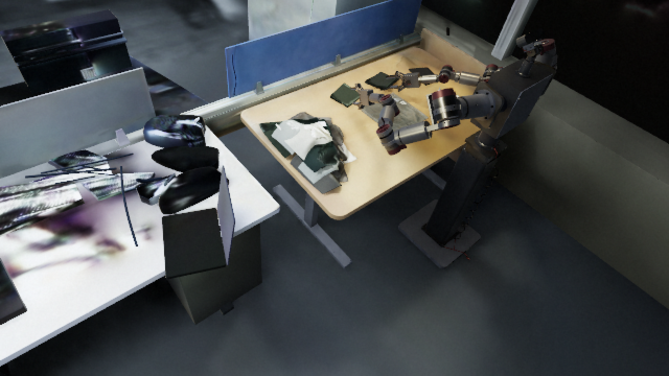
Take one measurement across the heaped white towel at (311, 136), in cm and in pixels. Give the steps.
True size ≈ 19.3 cm
Edges: (292, 149), (324, 128)
Size in pixels = √((324 − 292)² + (149 − 128)²) = 38 px
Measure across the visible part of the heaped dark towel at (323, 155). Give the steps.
True size ≈ 17.3 cm
Edges: (304, 162), (336, 151)
Size in pixels = √((336 − 304)² + (162 − 151)²) = 34 px
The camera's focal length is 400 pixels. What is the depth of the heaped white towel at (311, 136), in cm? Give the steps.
Distance = focal length × true size / size in pixels = 400 × 19.3 / 38 = 203.2 cm
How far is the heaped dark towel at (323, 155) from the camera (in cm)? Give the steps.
Distance = focal length × true size / size in pixels = 400 × 17.3 / 34 = 203.5 cm
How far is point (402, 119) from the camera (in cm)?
239.8
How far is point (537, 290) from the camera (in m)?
2.589
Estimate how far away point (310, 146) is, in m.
1.975
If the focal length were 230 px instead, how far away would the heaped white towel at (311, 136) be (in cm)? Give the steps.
Distance = focal length × true size / size in pixels = 230 × 19.3 / 38 = 116.8 cm
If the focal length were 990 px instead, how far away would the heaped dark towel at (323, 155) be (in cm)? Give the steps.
Distance = focal length × true size / size in pixels = 990 × 17.3 / 34 = 503.7 cm
